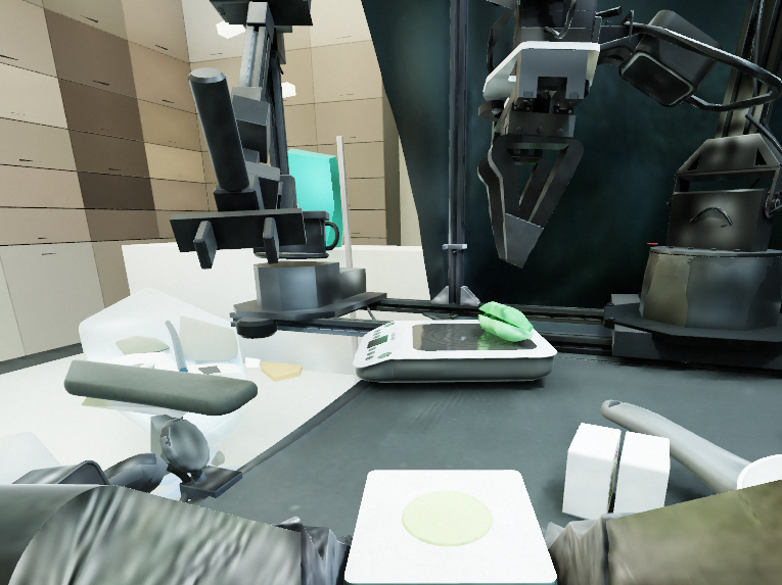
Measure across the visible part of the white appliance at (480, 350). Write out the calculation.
Actual size ≈ 18.6 cm
Edges: (355, 353), (555, 349)
Size in pixels = √((555 − 355)² + (353 − 349)²) = 200 px
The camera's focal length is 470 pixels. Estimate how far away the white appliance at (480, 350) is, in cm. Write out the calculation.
Depth = focal length × actual size / size in pixels = 470 × 18.6 / 200 = 43.7 cm
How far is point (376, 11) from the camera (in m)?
0.744
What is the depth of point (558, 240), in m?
0.689
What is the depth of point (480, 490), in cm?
10.6
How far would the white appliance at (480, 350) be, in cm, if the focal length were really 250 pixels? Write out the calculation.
Depth = focal length × actual size / size in pixels = 250 × 18.6 / 200 = 23.2 cm
